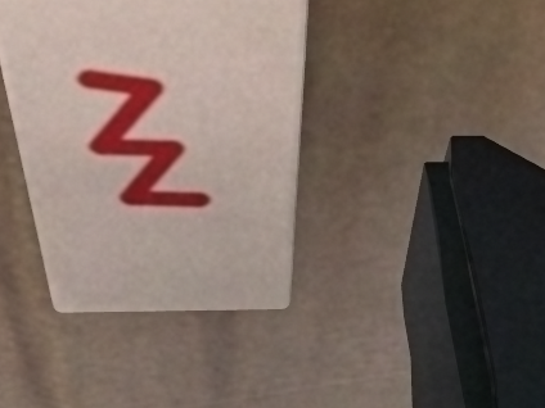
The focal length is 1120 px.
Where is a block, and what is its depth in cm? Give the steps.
Pixel: (166, 91)
Opposite edges: (1, 67), (304, 65)
Size in pixels = sqrt((304 - 1)**2 + (67 - 65)**2) = 303 px
True size ~ 2.9 cm
Distance from the camera = focal length * true size / size in pixels = 1120 * 2.9 / 303 = 10.7 cm
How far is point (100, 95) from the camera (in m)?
0.108
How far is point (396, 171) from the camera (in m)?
0.165
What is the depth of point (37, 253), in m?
0.178
